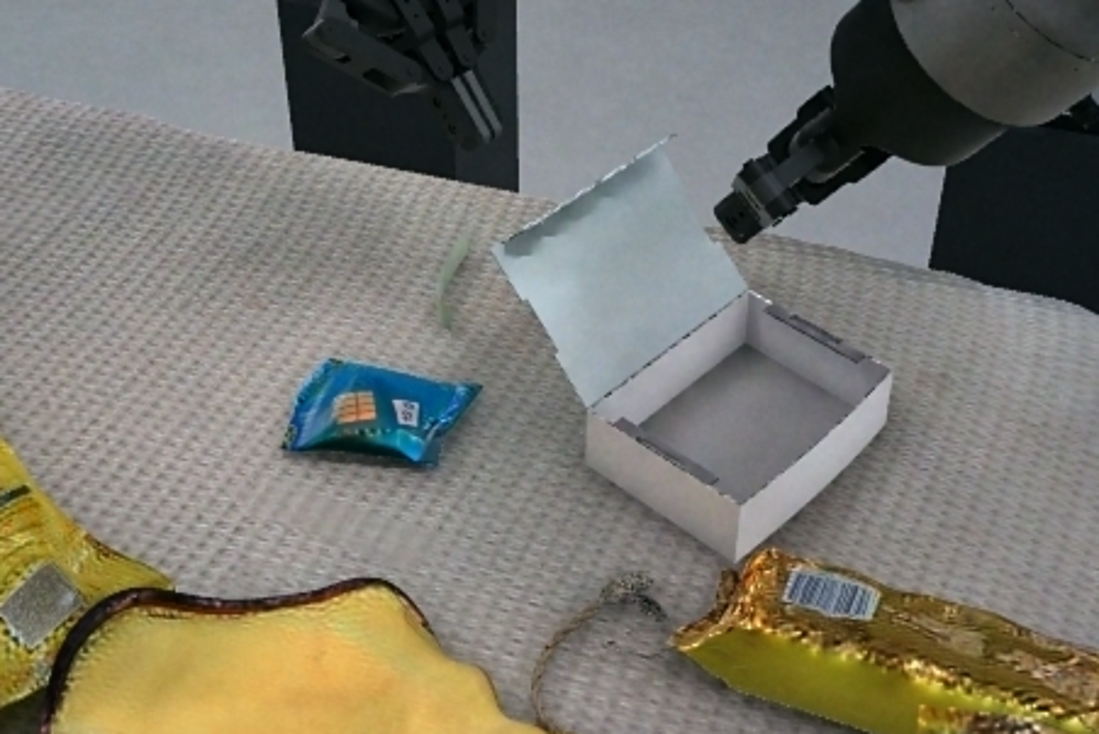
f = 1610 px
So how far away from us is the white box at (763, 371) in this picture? It's 86.8 centimetres away.
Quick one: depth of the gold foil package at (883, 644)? Roughly 66.1 centimetres.
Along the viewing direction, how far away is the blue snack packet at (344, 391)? Its depth is about 83.4 centimetres.
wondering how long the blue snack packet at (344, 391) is Best guess, 8.6 centimetres.
